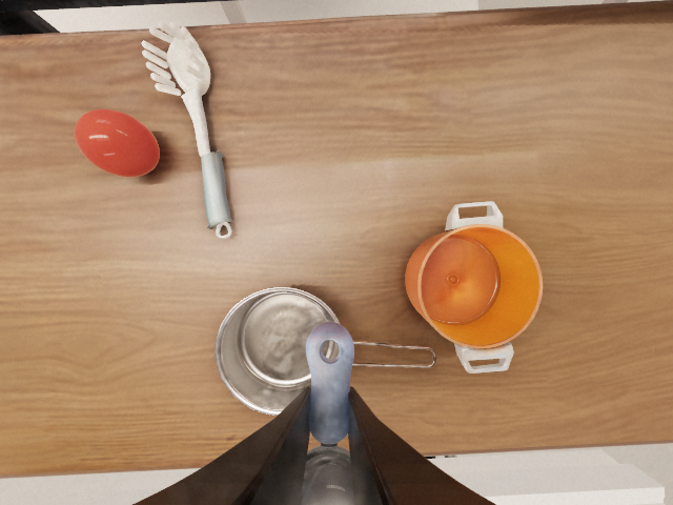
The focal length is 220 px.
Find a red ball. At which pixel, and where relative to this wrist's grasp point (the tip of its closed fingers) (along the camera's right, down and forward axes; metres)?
(130, 143), offset (-0.141, -0.142, 0.052)

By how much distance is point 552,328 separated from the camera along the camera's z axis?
0.190 meters

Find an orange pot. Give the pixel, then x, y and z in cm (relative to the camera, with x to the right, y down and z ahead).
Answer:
[456,267], at (10.1, 1.3, 18.5)

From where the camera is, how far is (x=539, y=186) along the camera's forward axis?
0.189 metres

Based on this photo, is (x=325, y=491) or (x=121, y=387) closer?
(x=325, y=491)

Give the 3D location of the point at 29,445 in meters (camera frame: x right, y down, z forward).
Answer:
(-0.267, 0.168, 0.192)

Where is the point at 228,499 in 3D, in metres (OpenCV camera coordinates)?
(-0.016, 0.037, 0.033)

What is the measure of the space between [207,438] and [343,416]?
0.183 meters

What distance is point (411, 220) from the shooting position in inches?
7.47

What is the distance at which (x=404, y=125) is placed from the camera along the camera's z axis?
0.620 feet

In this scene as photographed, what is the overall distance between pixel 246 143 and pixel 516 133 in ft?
0.762

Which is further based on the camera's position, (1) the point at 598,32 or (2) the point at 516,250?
(1) the point at 598,32

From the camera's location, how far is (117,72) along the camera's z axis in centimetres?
18.9

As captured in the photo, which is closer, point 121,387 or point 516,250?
point 516,250

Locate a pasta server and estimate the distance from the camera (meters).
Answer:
(181, 64), 0.182 meters

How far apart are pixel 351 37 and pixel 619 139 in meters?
0.246

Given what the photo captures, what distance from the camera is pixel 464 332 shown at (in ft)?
0.556

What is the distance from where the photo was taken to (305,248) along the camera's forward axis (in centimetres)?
19.0

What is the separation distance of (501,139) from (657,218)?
15.1 cm

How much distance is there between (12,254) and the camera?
0.625 feet
